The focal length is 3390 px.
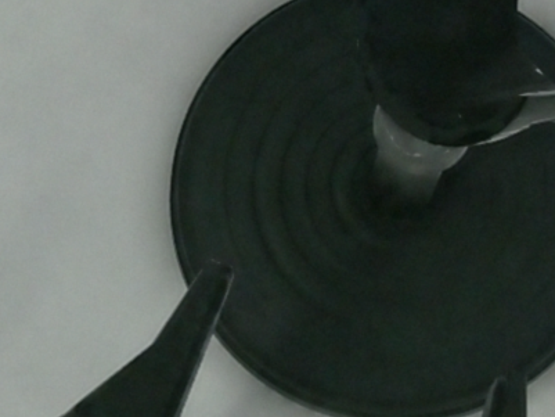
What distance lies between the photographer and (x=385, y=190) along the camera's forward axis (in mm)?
816

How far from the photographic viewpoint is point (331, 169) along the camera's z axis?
2.800ft

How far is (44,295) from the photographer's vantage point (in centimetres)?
86.8

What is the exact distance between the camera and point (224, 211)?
85.4 cm

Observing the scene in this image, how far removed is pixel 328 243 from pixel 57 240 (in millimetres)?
72

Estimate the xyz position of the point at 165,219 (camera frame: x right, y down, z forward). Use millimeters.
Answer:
(-29, 3, 872)

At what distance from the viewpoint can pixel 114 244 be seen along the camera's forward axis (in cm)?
87.1

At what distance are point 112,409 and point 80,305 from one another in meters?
0.231

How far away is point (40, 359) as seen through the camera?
34.06 inches

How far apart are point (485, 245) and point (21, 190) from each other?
12.1 centimetres

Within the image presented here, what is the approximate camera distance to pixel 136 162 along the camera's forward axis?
2.871 feet

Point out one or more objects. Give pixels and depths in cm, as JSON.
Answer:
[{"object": "black round base stand", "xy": [392, 173], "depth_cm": 78.9}]

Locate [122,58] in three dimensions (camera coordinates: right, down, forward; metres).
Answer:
(-0.040, -0.039, 0.880)

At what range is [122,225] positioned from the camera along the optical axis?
0.872m

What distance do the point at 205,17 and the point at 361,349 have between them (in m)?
0.100
